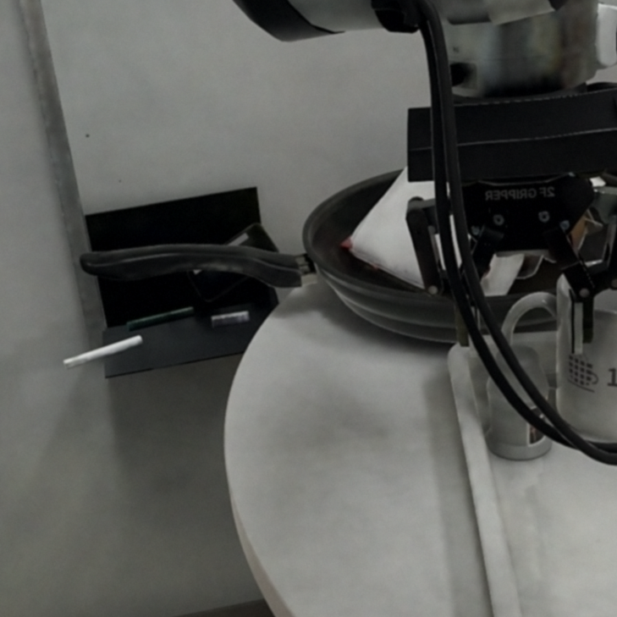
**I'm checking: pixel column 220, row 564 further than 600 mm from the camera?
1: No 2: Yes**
2

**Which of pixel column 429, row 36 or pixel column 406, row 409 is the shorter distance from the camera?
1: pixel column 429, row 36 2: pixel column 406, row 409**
1

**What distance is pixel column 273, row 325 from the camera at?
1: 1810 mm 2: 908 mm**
2

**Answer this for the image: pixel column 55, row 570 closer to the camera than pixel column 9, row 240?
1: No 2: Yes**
1

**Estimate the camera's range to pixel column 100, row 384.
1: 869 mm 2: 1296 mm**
2

